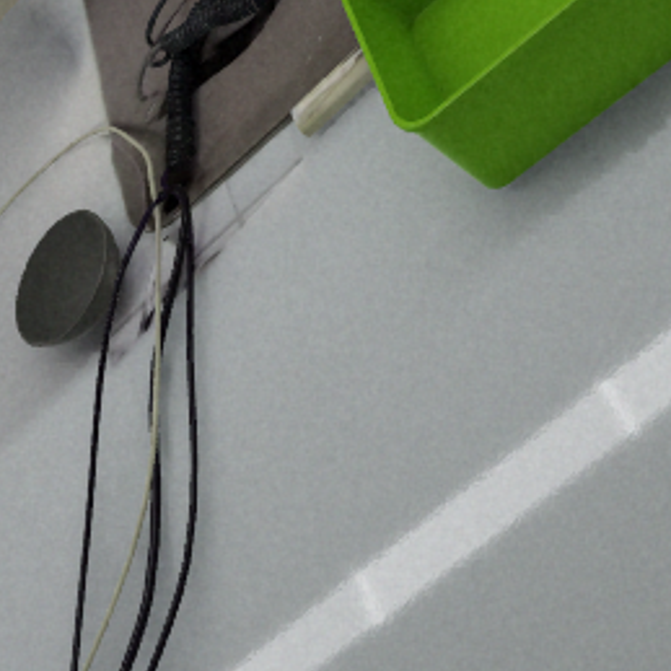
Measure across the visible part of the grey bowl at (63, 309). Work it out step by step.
True size ≈ 8.8 cm
Edge pixels: (50, 346), (86, 210)
Apparent size = √((86 - 50)² + (346 - 210)²) = 141 px
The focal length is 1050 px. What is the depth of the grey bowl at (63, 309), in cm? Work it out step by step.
Distance from the camera = focal length · true size / apparent size = 1050 · 8.8 / 141 = 65.5 cm
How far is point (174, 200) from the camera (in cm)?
64.6
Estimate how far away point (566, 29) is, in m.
0.42
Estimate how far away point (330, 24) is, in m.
0.61
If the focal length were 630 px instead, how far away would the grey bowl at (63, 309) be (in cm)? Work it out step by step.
Distance from the camera = focal length · true size / apparent size = 630 · 8.8 / 141 = 39.3 cm
